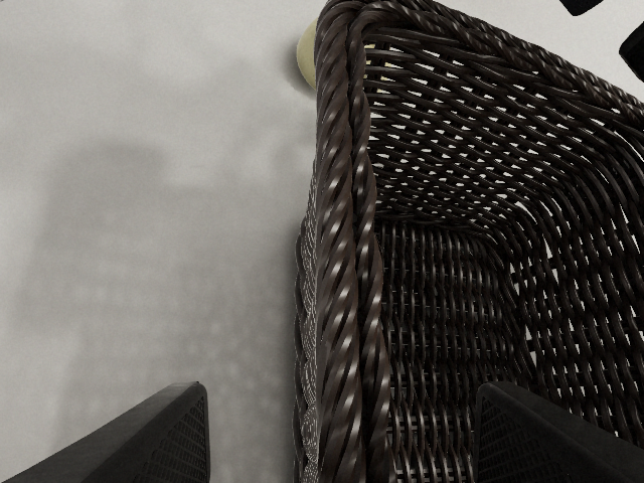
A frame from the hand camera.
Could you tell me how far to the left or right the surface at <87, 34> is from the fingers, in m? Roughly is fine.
For the surface at <87, 34>: 0.13 m to the left.
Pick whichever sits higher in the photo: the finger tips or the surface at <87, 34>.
The surface at <87, 34> is higher in the photo.
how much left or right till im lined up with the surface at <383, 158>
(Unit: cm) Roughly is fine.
For the surface at <383, 158>: 3 cm to the right.
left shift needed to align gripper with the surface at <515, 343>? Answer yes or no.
no
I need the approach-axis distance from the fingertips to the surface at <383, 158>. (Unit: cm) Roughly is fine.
About 14 cm, forward only.
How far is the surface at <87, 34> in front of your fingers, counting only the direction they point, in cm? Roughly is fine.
Roughly 17 cm ahead of the tips.
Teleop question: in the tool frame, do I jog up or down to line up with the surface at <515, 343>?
To aim directly at the surface at <515, 343>, the end effector must shift, in its own frame, down.
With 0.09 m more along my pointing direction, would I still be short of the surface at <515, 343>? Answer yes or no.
yes
